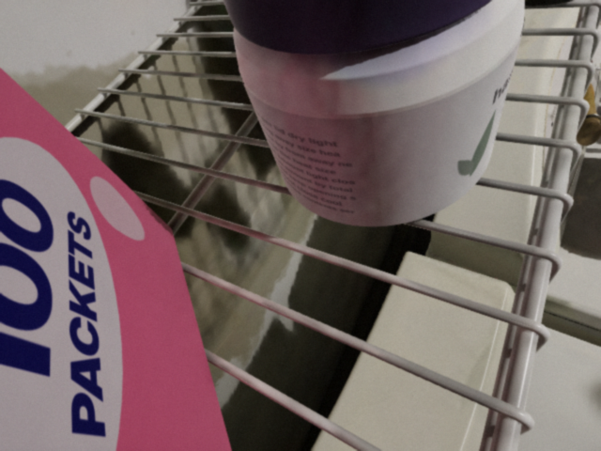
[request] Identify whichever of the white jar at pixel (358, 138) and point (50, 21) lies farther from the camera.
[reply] The farther one is point (50, 21).
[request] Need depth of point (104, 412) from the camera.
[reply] It's about 0.067 metres away.
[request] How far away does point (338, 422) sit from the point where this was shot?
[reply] Maybe 0.307 metres.
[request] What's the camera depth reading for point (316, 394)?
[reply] Its depth is about 1.018 metres.
